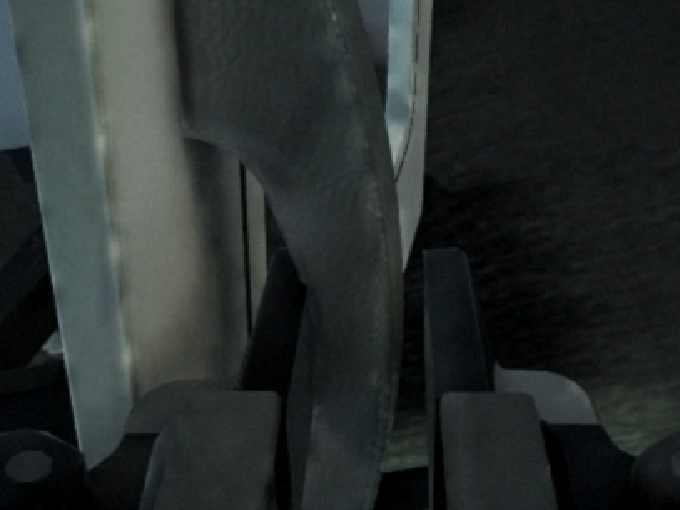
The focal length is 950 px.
**Give me the depth of the point at x=311, y=99. Round it.**
Approximately 12 centimetres.

**Give me the depth of the point at x=288, y=505. Round it.**
Approximately 12 centimetres.

**Give me the depth of the point at x=256, y=487. Round it.**
Approximately 9 centimetres.

**Give me the depth of the point at x=348, y=101. Round it.**
Approximately 12 centimetres.

